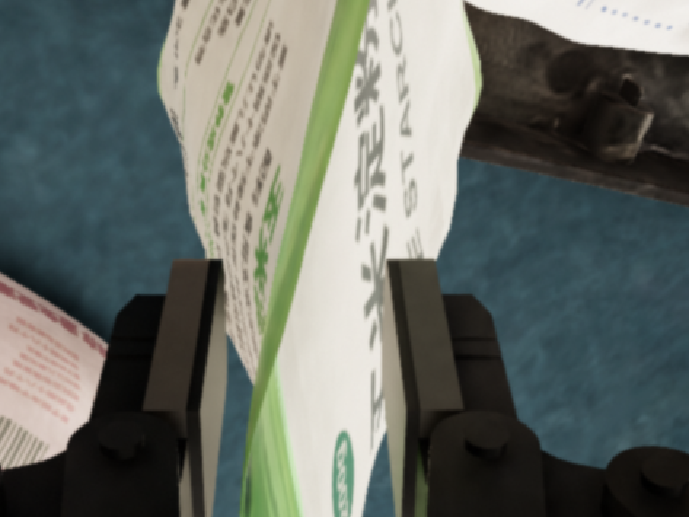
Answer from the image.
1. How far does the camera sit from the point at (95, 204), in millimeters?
411 millimeters.
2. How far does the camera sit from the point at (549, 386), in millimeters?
507 millimeters.
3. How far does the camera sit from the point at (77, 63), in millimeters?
385 millimeters.
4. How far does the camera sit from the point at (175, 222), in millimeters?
422 millimeters.
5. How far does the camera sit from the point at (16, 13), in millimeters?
372 millimeters.
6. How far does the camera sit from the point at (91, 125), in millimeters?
397 millimeters.
